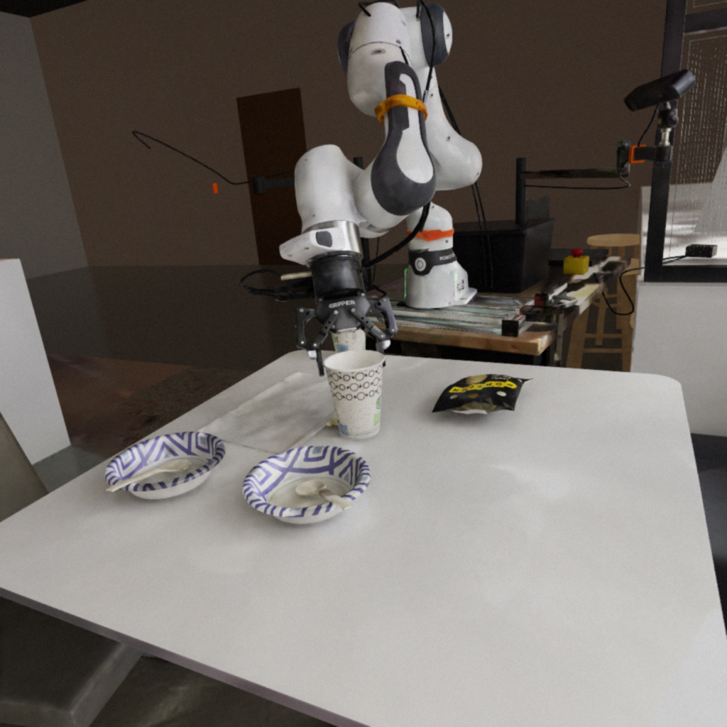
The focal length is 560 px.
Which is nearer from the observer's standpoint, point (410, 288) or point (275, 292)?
point (275, 292)

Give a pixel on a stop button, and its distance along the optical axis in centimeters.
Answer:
(581,263), 188.0 centimeters

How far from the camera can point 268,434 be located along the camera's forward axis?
2.770 feet

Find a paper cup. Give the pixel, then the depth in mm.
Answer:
[350,398], 779 mm

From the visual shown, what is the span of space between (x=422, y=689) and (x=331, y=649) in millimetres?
82

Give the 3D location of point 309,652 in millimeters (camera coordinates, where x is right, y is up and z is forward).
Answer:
(-45, -237, 457)

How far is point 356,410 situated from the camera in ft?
2.581

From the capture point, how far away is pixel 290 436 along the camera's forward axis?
0.833 meters

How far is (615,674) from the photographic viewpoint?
417 mm

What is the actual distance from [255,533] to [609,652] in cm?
36.1

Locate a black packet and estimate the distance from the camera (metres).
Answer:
[484,386], 0.852 metres

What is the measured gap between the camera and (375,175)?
2.605 ft

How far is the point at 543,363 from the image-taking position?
2.287m

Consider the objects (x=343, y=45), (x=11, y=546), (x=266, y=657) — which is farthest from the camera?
(x=343, y=45)

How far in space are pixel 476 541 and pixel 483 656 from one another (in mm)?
143

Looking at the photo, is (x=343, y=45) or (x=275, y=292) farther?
(x=343, y=45)

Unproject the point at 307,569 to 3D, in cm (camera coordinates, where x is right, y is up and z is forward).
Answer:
(-5.6, -20.4, 55.3)

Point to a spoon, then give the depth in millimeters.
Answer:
(316, 486), 688 millimeters

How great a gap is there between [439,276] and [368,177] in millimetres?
590

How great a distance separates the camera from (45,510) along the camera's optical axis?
0.696 meters

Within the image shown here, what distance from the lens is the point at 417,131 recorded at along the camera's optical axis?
0.825 meters
